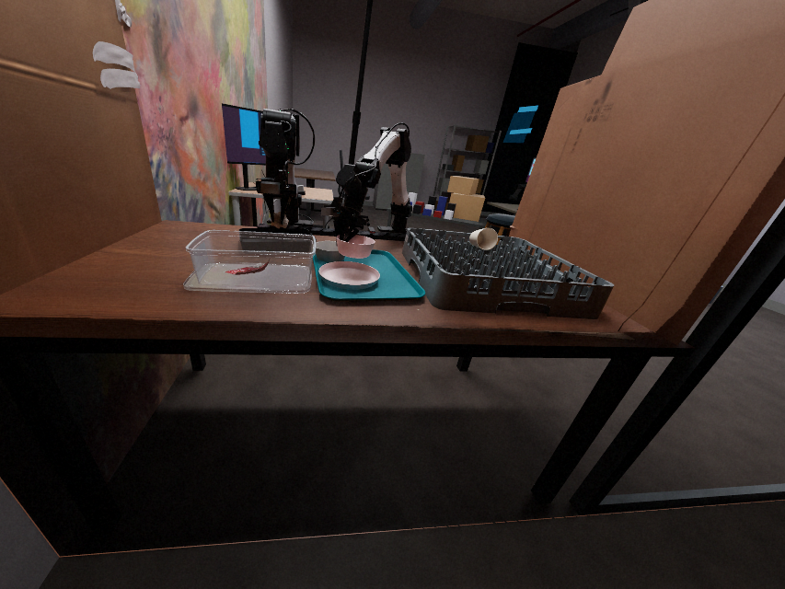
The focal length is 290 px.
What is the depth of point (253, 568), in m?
0.830
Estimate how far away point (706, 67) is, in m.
0.701
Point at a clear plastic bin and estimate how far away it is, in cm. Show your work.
Position in the image: (295, 256)
Edges: (190, 257), (312, 259)
Size in the image = √((312 - 190)² + (259 - 257)²) = 122 px
True size ≈ 29.5 cm
Depth = focal length · true size / size in the image = 290 · 29.5 / 122 = 70.1 cm
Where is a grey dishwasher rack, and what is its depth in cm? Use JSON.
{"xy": [446, 284], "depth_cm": 74.3}
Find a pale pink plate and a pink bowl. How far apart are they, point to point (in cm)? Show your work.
Pale pink plate: at (361, 280), depth ≈ 87.5 cm
Pink bowl: at (362, 247), depth ≈ 82.6 cm
Offset in the image plane ≈ 9.3 cm
Depth offset = 87.5 - 82.6 = 4.9 cm
Total distance = √(offset in the image plane² + depth offset²) = √(9.3² + 4.9²) = 10.5 cm
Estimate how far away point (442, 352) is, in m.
0.637
